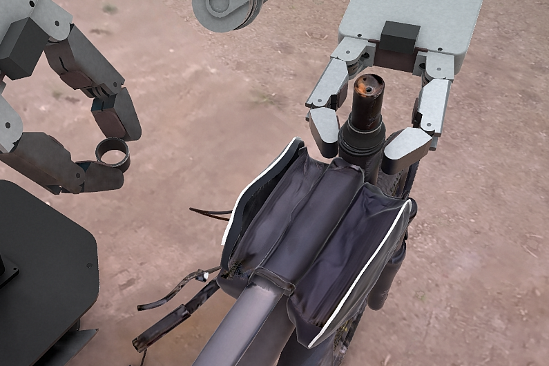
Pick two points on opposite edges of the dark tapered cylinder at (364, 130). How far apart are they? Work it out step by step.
Physical span ≈ 4.5 cm
Opposite edges: (342, 129), (385, 131)
Apparent span = √((385 − 342)² + (131 − 129)²) = 43 px
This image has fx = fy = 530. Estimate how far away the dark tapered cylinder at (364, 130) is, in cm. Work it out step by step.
Depth = focal length × physical span ÷ apparent span = 530 × 4.5 ÷ 43 = 55.5 cm
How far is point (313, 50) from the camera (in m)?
2.308
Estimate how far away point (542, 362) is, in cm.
138.2
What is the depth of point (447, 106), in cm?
210.4
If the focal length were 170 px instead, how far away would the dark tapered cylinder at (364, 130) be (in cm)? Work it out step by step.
Depth = focal length × physical span ÷ apparent span = 170 × 4.5 ÷ 43 = 17.8 cm
